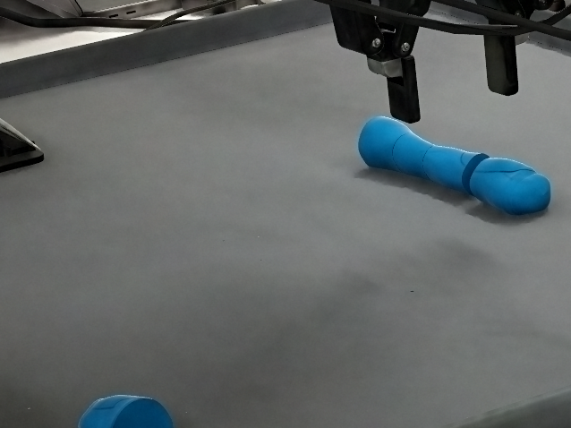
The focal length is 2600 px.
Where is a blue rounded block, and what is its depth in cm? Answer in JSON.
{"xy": [496, 190], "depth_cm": 148.5}
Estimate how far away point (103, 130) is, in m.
1.746
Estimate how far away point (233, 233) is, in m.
1.507
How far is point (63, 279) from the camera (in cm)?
145.5
